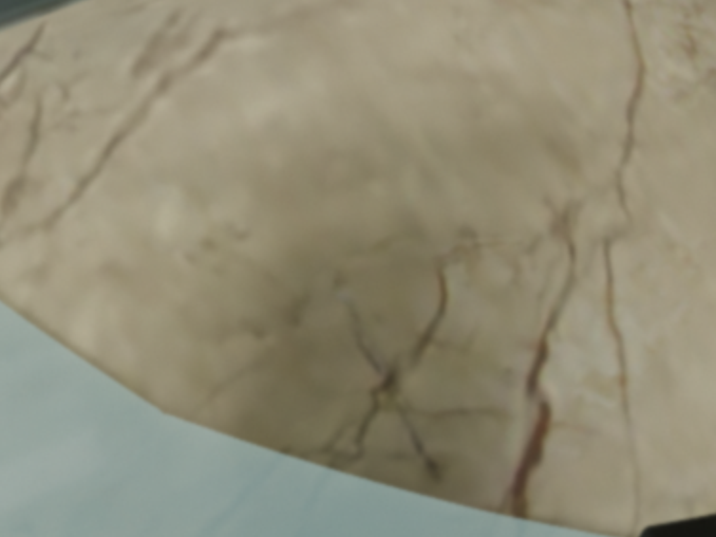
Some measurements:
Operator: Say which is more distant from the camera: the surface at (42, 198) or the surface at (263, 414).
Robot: The surface at (42, 198)
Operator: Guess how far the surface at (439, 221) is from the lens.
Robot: Around 208 millimeters
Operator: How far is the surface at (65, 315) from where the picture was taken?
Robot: Around 185 millimeters
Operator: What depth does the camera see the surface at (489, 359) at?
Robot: Around 187 millimeters
